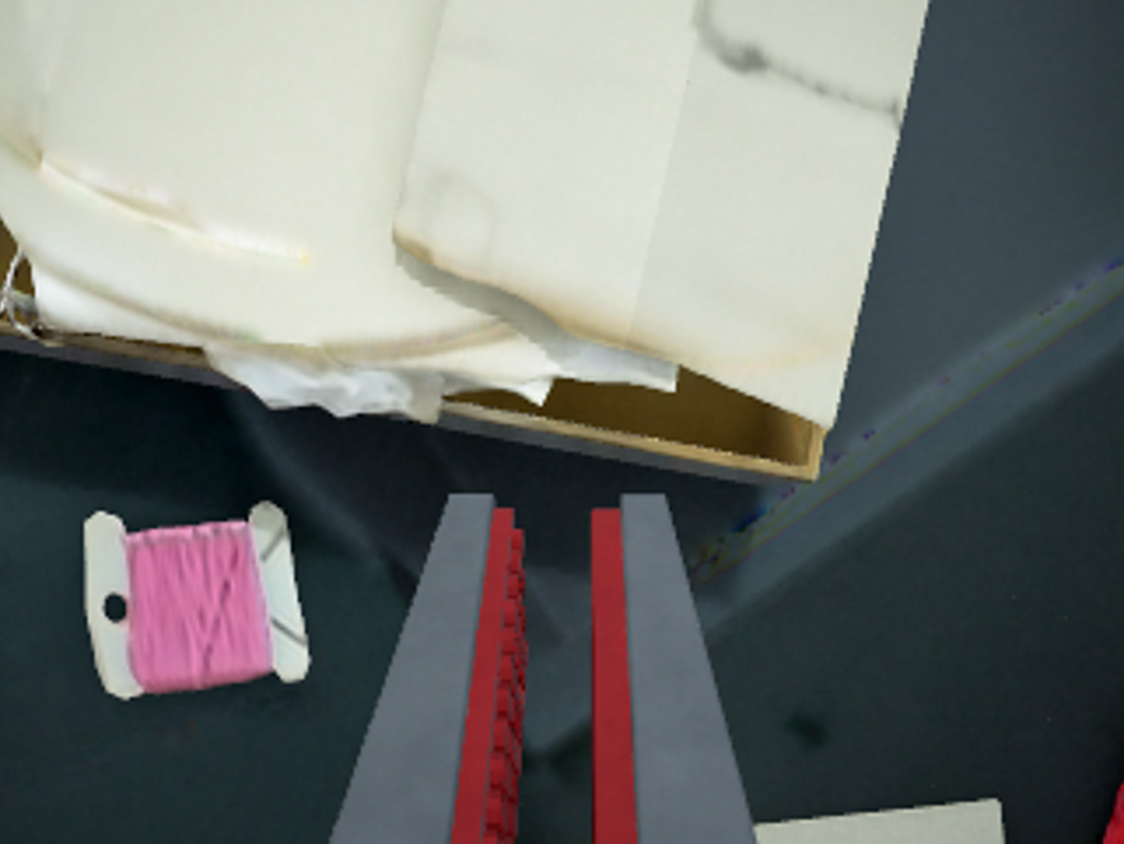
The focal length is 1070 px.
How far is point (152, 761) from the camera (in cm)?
21.9
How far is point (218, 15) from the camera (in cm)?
15.9
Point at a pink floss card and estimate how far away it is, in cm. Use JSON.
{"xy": [197, 604], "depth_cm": 21.2}
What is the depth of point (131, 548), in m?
0.211
